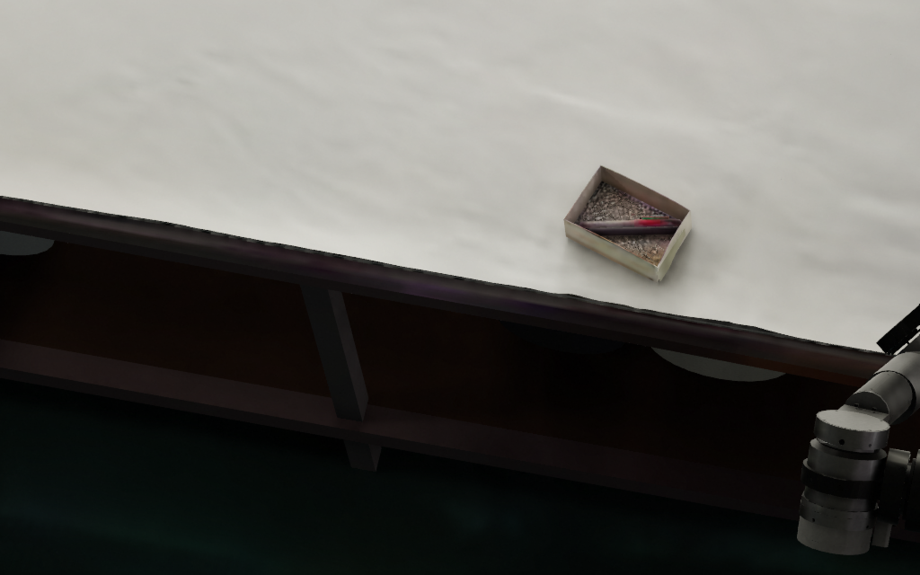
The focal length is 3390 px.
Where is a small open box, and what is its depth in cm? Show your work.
Pixel: (637, 188)
Opposite edges: (578, 197), (678, 248)
Span in the image = sqrt((678 - 578)^2 + (248 - 197)^2) = 112 px
Actual span: about 15.0 cm
Depth = focal length * actual span / span in the image = 3390 * 15.0 / 112 = 454.0 cm
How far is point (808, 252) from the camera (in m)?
4.463
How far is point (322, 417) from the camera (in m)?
5.131
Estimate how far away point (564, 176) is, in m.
4.538
